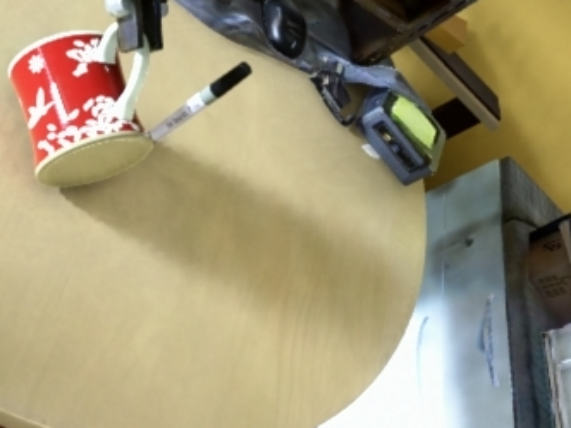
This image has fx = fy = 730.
Distance from camera: which is greater, the red mug located at (79,79) or the black computer mouse located at (281,16)? -> black computer mouse
I want the depth gap: how far behind the point at (2,389) is the point at (468,274) (m)? Round it. Leave out the unit. -> 1.23
In this picture, how far from the camera is the point at (394,303) (m)? Round it. Leave out the unit. -> 0.89
Less than 0.8 meters between the lens and the point at (525,212)? -> no
